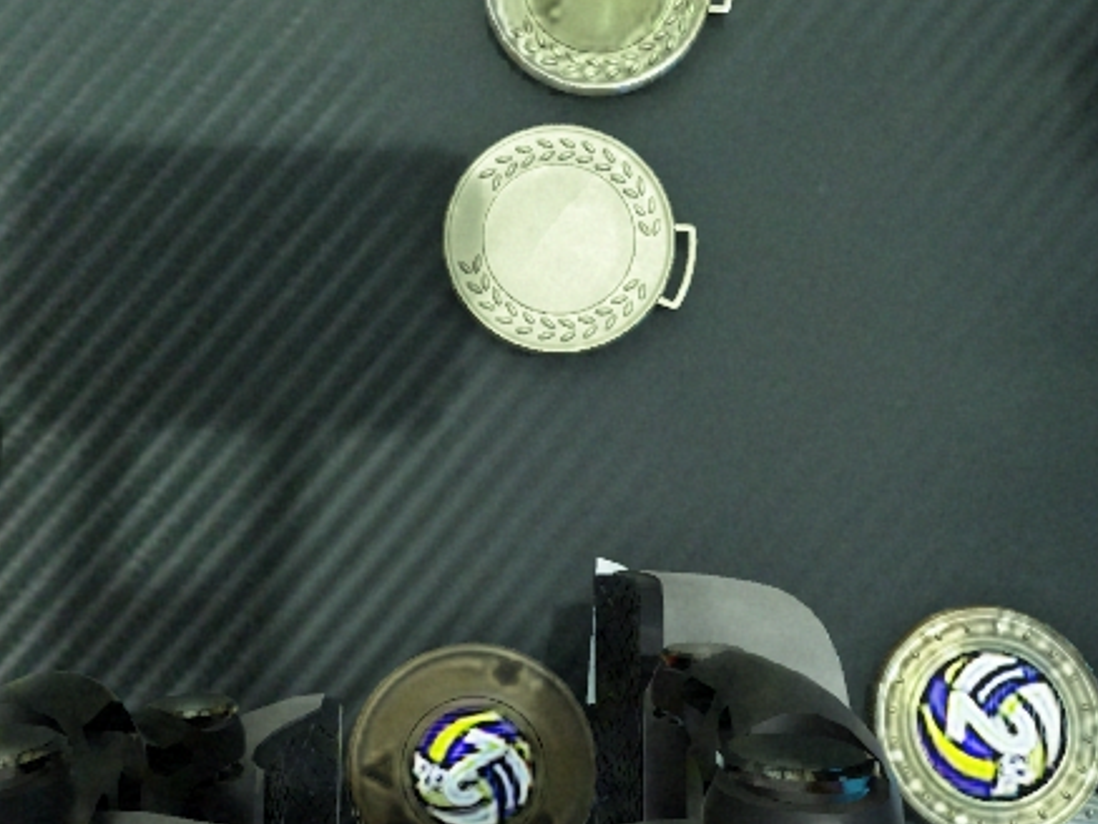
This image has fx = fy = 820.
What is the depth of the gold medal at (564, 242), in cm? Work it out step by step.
Real size ≈ 3.7 cm
Endpoints: (506, 135), (617, 339)
Size in pixels = √((617 − 506)² + (339 − 135)²) = 232 px
Distance from the camera = focal length × real size / size in pixels = 820 × 3.7 / 232 = 13.1 cm
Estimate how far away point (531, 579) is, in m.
0.131
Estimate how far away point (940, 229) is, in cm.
13.3
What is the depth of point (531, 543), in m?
0.131
